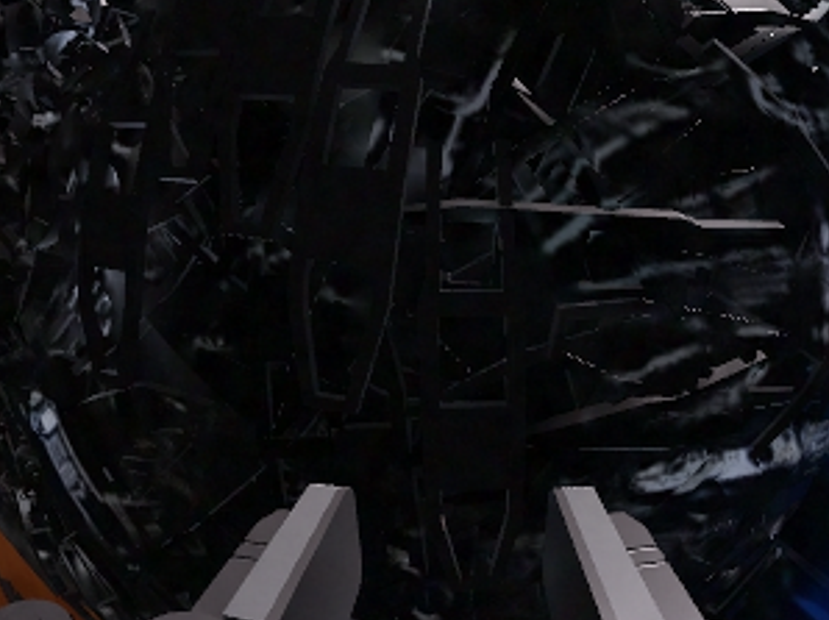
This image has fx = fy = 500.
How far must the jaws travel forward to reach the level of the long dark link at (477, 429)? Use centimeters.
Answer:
~3.0 cm
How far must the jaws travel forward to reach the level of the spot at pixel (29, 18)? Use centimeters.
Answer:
~4.2 cm
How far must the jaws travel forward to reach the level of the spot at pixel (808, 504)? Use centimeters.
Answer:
~7.5 cm
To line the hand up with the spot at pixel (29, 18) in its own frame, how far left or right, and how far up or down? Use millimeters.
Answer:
Left: 144 mm, then up: 130 mm
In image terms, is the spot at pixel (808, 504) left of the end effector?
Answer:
Nope
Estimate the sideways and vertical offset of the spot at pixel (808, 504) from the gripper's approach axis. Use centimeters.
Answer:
Right: 13.8 cm, then down: 5.0 cm
